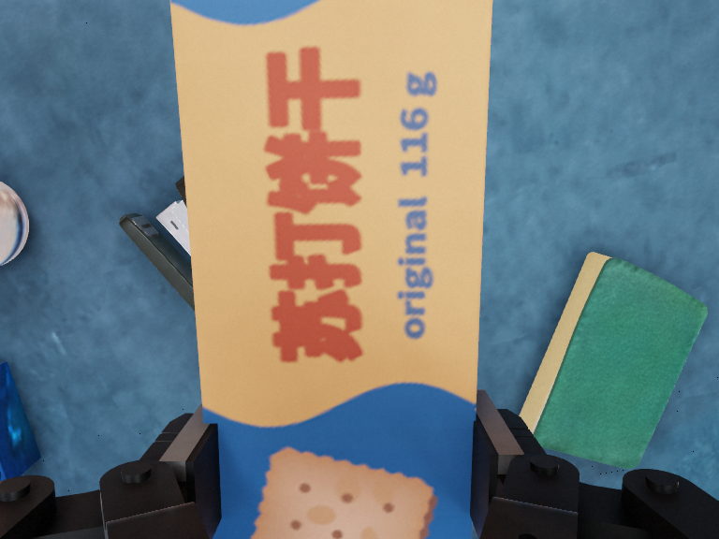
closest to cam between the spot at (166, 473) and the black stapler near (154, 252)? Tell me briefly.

The spot at (166, 473), it seems.

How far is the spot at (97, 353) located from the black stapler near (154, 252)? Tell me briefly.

Estimated: 85 millimeters.

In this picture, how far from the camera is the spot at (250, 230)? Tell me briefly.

Roughly 124 millimeters.

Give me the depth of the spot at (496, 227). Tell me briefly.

376 millimeters.

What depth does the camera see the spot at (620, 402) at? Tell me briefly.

I'd estimate 362 millimeters.

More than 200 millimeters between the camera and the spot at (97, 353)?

yes

